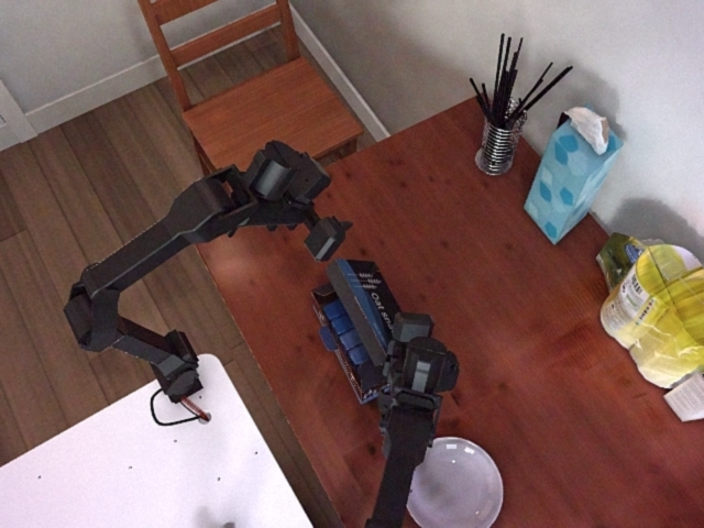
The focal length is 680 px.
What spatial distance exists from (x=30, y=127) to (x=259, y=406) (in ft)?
4.542

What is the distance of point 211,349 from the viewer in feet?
7.094

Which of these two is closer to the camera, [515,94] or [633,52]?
[633,52]

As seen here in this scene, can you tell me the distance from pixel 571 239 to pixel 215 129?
1090mm

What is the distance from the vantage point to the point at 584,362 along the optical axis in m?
1.344

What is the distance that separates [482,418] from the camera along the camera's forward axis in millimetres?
1296

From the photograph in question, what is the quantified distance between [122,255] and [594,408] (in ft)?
2.981

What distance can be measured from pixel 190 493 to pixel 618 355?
86.1 centimetres

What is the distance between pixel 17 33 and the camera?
2236mm

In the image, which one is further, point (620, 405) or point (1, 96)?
point (1, 96)

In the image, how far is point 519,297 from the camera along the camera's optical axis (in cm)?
141.2

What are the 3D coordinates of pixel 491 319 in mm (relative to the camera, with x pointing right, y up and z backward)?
(284, -113, -1390)

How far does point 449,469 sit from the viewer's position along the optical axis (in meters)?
1.247

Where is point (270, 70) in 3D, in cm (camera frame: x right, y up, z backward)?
(-25.8, 60.8, -214.4)

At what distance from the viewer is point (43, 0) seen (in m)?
2.199

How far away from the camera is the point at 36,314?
223.1 centimetres

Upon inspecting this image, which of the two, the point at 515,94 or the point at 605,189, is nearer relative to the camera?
the point at 605,189
